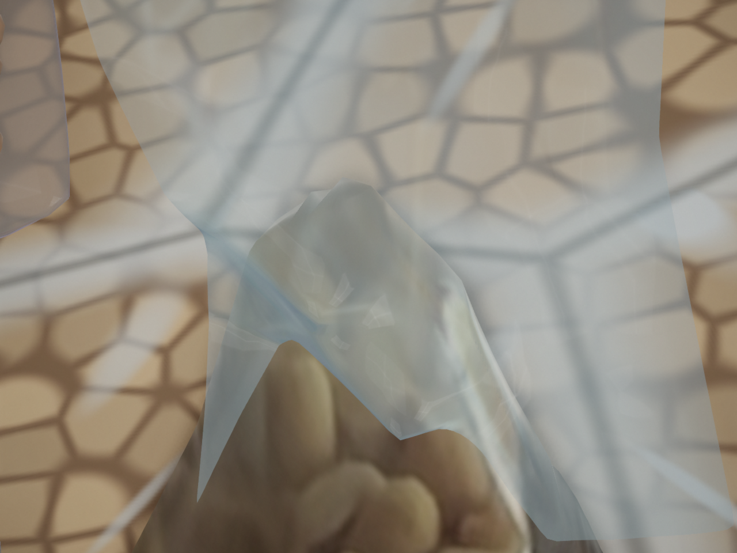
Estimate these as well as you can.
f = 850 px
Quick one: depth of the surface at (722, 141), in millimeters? 107 millimeters.
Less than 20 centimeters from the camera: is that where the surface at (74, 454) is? Yes.
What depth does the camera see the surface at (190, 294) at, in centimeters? 12.2 centimeters.
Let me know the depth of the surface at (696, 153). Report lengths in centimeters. 10.8 centimeters.
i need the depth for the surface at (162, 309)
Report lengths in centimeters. 12.3 centimeters.
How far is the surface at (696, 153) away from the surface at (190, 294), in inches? 2.8 inches.
